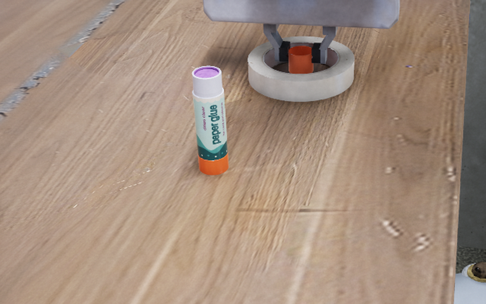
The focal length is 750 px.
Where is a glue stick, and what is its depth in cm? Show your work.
Location: (205, 108)
Opposite edges: (205, 66), (214, 174)
Size in pixels = sqrt((214 - 205)**2 + (174 - 66)**2) = 108 px
Physical size ~ 9.7 cm
Depth = focal length * physical size / size in pixels = 750 * 9.7 / 108 = 67.4 cm
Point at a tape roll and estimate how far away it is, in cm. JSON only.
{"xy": [261, 71], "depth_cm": 78.3}
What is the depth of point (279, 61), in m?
0.85
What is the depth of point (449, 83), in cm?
79.2
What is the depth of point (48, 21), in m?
0.99
